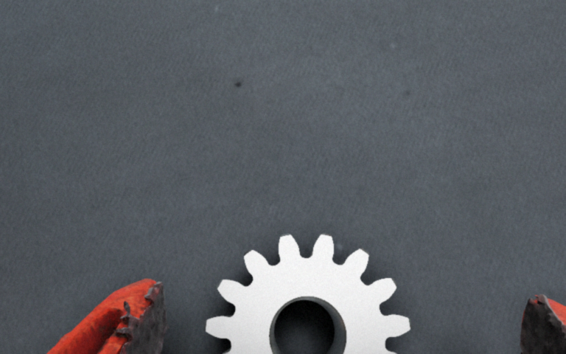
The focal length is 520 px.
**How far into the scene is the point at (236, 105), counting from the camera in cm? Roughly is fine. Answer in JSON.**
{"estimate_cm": 15}

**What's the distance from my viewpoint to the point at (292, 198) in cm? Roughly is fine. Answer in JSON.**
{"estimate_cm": 14}

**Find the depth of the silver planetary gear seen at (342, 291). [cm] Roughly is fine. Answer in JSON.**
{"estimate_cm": 11}

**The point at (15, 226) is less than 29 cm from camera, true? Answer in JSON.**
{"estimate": true}

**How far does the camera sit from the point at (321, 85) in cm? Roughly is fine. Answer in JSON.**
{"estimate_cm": 15}

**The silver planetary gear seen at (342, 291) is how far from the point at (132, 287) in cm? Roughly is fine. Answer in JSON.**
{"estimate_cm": 4}

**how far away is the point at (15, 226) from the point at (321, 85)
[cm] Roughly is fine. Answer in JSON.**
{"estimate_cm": 9}

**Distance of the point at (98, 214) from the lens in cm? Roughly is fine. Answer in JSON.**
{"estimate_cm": 14}

